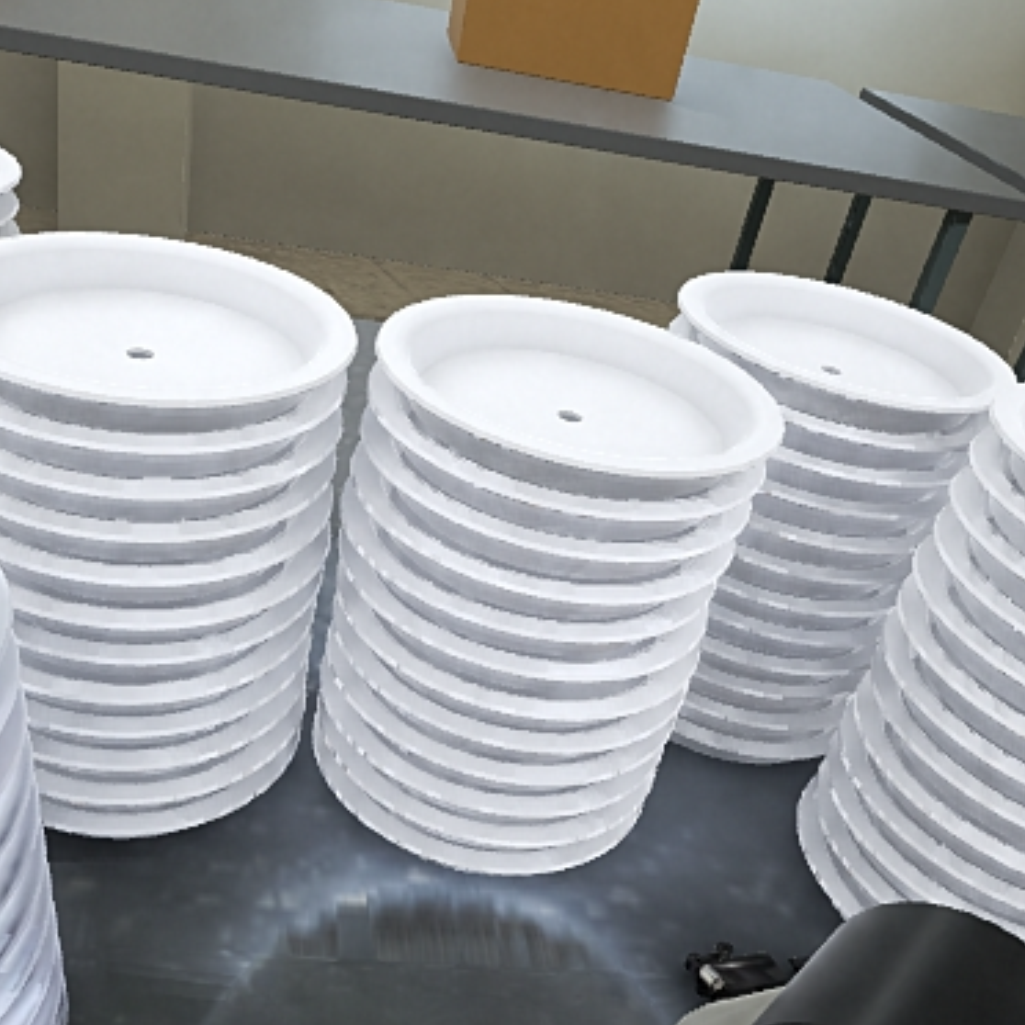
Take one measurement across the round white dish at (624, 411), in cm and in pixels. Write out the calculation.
Real size ≈ 17.0 cm
Endpoints: (375, 349), (776, 449)
Size in the image = √((776 - 375)² + (449 - 349)²) = 413 px
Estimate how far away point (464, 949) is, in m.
0.549
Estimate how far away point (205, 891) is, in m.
0.550
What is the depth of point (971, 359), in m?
0.645
